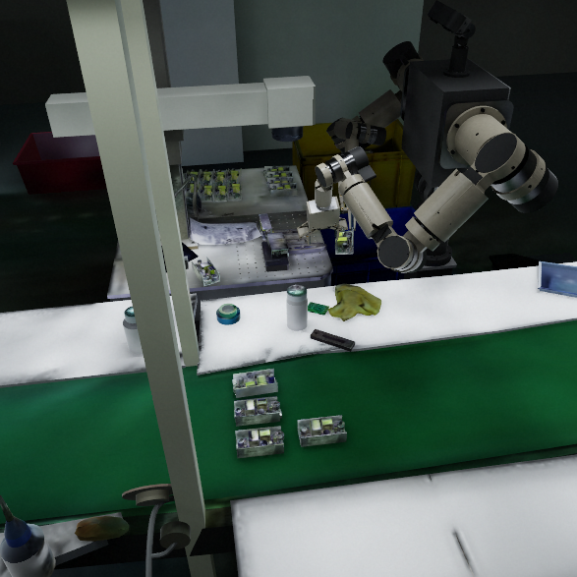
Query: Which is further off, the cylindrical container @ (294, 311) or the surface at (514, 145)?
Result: cylindrical container @ (294, 311)
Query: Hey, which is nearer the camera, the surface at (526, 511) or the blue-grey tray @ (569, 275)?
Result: surface at (526, 511)
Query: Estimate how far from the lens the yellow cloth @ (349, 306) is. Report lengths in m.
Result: 1.64
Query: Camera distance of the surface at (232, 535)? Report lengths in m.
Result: 1.14
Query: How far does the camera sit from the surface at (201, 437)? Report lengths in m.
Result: 1.30
